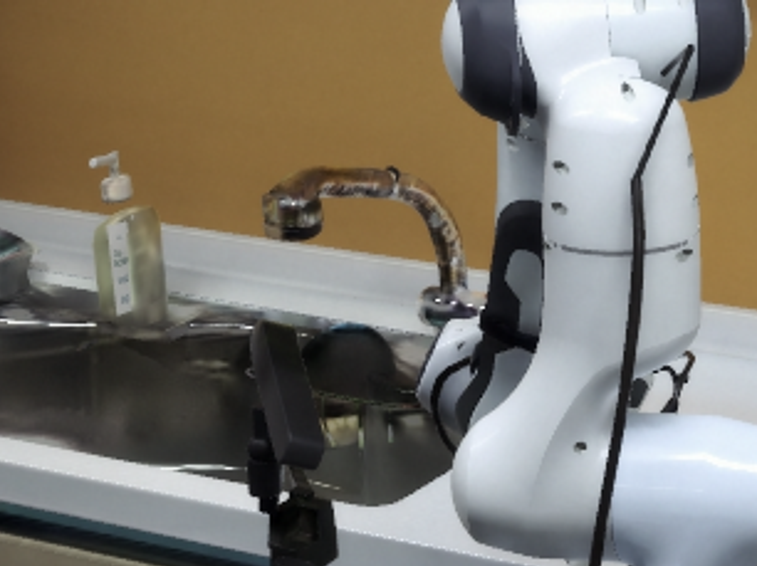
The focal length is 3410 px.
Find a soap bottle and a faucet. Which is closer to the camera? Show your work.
Soap bottle: at (122, 248), depth: about 382.8 cm
Faucet: at (295, 198), depth: about 344.6 cm
Compare the depths: 344.6 < 382.8
Answer: faucet
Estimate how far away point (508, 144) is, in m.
2.588
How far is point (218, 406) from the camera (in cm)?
389.9
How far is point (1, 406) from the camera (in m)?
3.945
